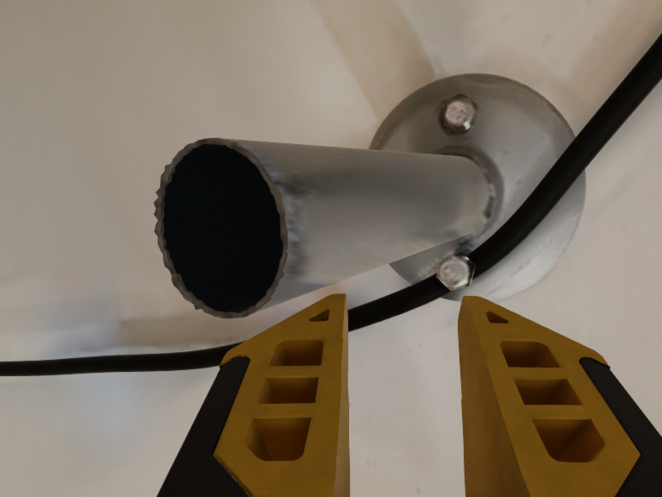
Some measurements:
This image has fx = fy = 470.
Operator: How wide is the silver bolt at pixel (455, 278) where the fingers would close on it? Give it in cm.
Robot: Approximately 1.2 centimetres.
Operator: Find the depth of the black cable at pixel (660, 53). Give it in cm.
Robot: Approximately 12.2 centimetres.
